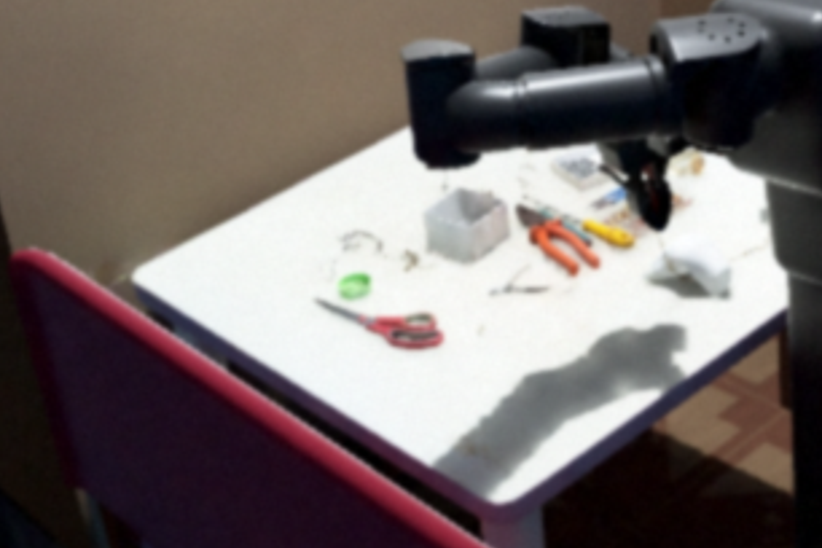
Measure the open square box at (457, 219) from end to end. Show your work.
Real span ≈ 13.3 cm
Opposite edges: (425, 209), (509, 237)
Span in pixels = sqrt((509 - 425)^2 + (237 - 209)^2) = 89 px
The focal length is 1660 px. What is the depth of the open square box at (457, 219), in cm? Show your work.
Depth = focal length * real span / span in pixels = 1660 * 13.3 / 89 = 248.1 cm
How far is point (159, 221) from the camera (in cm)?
257.9
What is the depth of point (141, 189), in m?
2.540
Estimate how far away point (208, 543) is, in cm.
168.5
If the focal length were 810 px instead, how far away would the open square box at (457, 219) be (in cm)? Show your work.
Depth = focal length * real span / span in pixels = 810 * 13.3 / 89 = 121.0 cm
